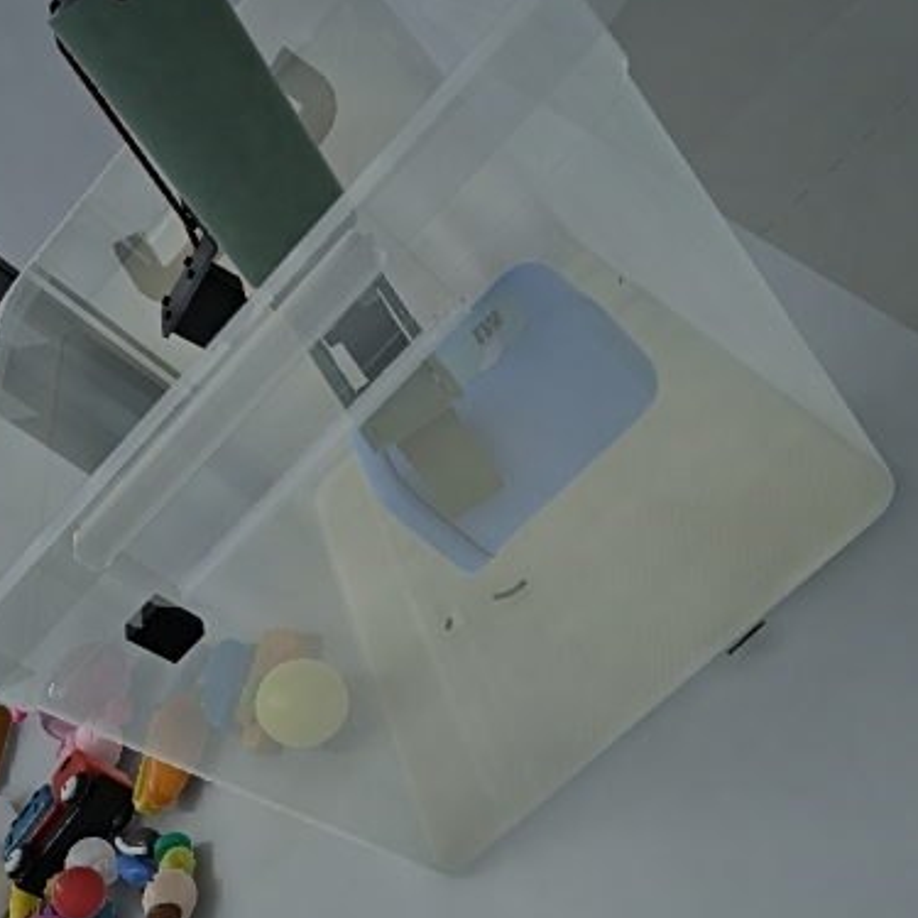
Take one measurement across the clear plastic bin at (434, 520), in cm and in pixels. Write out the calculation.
Physical span ≈ 24.4 cm
Edge pixels: (15, 707), (676, 147)
Span in pixels = √((676 - 15)² + (707 - 147)²) = 866 px
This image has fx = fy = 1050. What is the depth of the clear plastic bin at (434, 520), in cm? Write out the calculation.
Depth = focal length × physical span / span in pixels = 1050 × 24.4 / 866 = 29.6 cm
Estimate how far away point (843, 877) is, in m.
0.309
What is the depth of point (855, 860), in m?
0.309
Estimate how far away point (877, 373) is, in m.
0.405
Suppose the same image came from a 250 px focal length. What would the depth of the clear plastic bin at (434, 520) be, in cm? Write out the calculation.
Depth = focal length × physical span / span in pixels = 250 × 24.4 / 866 = 7.0 cm
